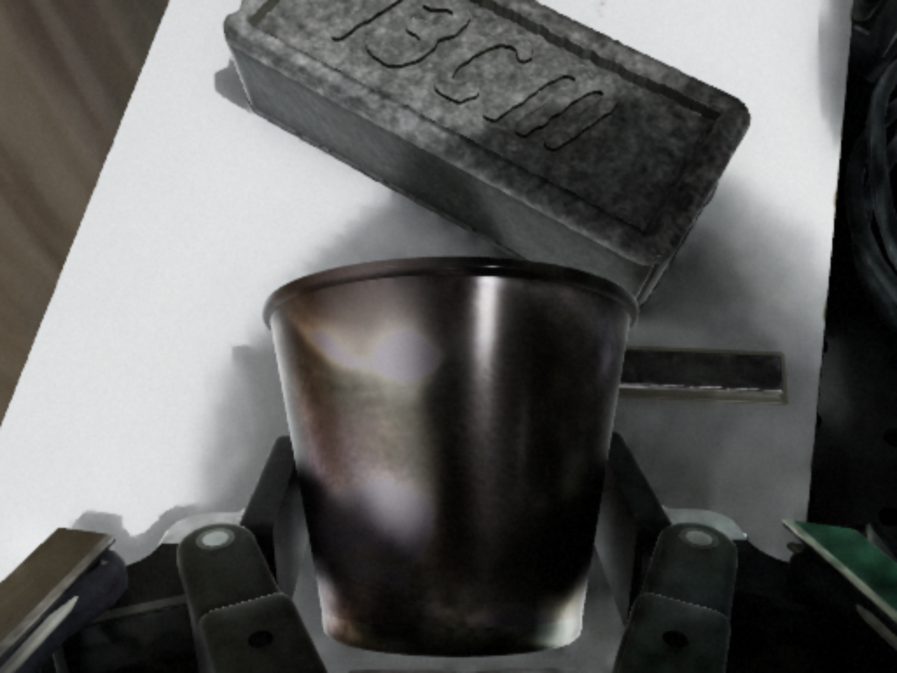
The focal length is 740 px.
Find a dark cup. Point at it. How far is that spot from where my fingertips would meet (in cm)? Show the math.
Where the fingertips would meet: pixel (448, 467), depth ≈ 16.4 cm
Dark cup: pixel (476, 394), depth ≈ 11.5 cm
Forward = object depth - fingertip depth = 11.5 - 16.4 = -4.9 cm
Right of the fingertips ≈ 0.3 cm
Down from the fingertips ≈ -1.4 cm
Distance = sqrt(forward^2 + right^2 + down^2) = sqrt((-4.9)^2 + 0.3^2 + (-1.4)^2) = 5.1 cm
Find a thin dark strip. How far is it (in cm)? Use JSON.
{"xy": [740, 369], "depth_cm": 18.3}
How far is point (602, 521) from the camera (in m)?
0.146
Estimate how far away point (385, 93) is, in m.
0.181
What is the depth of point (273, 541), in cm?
12.1
